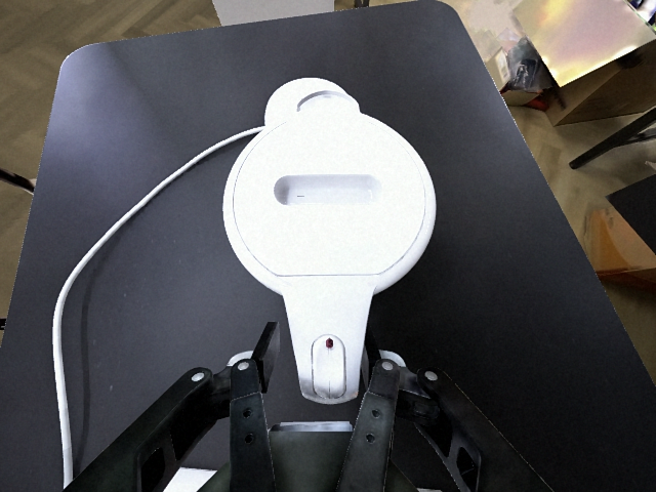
true distance the white kettle at (297,231) to the power cord at (68,479) - 34.0 cm
depth to the white kettle at (297,231) - 12.0 cm
point (182,277) camera depth - 27.7 cm
the power cord at (68,479) depth (from camera) - 21.6 cm
depth to point (267,251) - 11.9 cm
